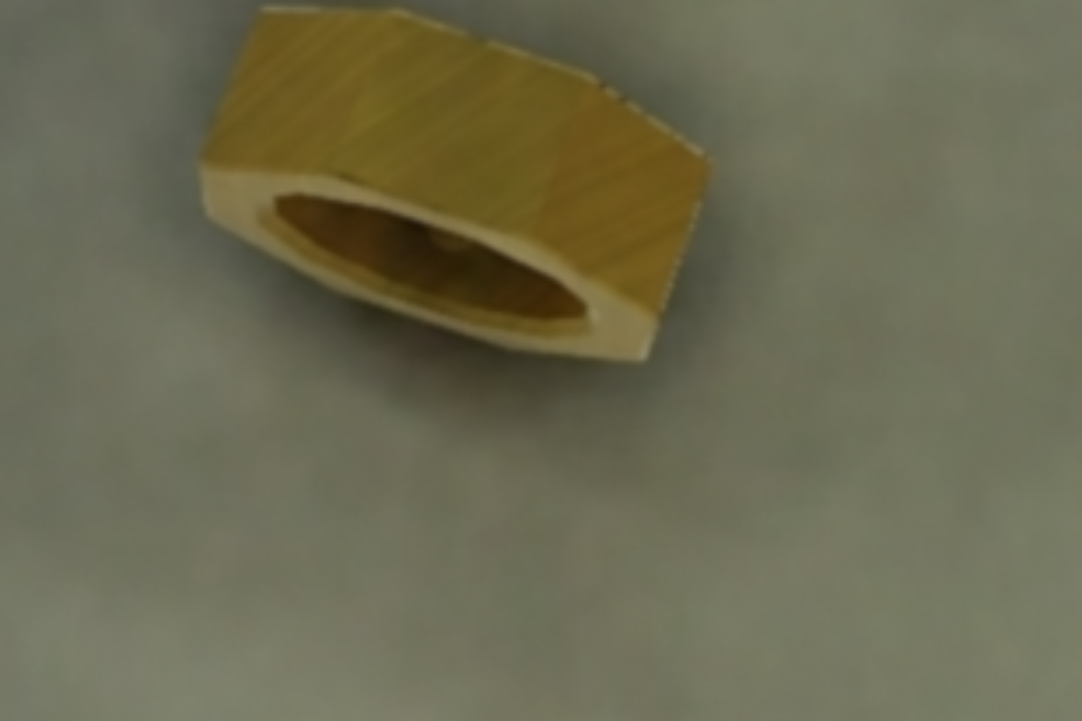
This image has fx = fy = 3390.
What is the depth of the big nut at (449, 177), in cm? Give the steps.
Real size ≈ 2.7 cm
Edge pixels: (224, 101), (679, 256)
Apparent size = √((679 − 224)² + (256 − 101)²) = 481 px
Distance from the camera = focal length × real size ÷ apparent size = 3390 × 2.7 ÷ 481 = 19.0 cm
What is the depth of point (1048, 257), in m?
0.215
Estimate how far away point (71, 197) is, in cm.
20.6
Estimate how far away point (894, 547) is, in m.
0.207
